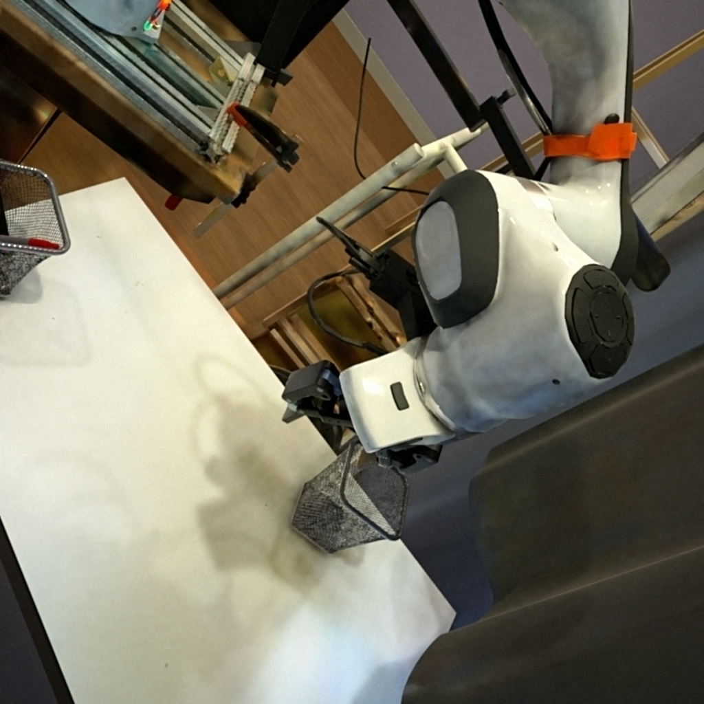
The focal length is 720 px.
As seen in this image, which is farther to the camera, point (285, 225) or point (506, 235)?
point (285, 225)

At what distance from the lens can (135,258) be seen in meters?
0.89

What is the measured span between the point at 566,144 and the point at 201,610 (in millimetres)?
556

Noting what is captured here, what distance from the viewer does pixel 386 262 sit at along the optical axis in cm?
60.3

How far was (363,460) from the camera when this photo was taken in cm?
71.3

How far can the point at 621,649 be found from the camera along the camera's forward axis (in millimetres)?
550

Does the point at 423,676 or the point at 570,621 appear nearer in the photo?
the point at 570,621

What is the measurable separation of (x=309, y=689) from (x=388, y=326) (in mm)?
1416

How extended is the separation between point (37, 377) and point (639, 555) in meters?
0.64

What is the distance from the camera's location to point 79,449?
0.71 meters

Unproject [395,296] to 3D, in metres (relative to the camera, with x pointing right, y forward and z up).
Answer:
(0.036, 0.601, 0.046)

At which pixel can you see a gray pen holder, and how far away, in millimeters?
(310, 524), 886 millimeters

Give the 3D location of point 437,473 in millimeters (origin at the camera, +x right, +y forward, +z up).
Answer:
(190, 1599, -270)

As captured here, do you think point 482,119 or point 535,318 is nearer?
point 535,318

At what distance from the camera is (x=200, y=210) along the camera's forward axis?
220.7 cm

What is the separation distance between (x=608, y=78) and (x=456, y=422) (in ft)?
0.90

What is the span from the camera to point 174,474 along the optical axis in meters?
0.78

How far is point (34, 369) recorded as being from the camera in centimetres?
72.2
